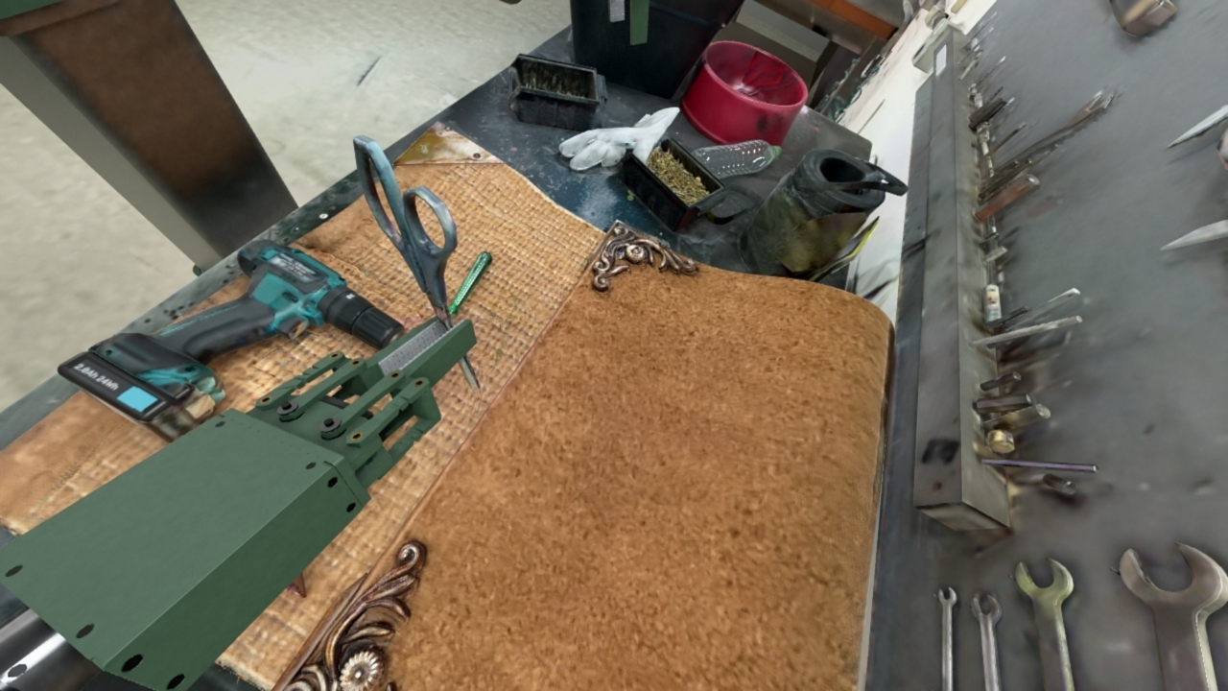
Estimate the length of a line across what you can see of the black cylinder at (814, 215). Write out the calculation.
Physical size ≈ 16.0 cm
Opposite edges: (777, 186), (859, 251)
Size in the image = √((859 - 777)² + (251 - 186)²) = 105 px
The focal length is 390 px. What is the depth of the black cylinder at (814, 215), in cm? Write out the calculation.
Distance = focal length × physical size / size in the image = 390 × 16.0 / 105 = 59.4 cm
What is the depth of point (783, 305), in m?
0.52
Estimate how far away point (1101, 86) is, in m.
0.45
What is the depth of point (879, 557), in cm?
40.6
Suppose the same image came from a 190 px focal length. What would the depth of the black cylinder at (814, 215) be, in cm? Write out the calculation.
Distance = focal length × physical size / size in the image = 190 × 16.0 / 105 = 29.0 cm
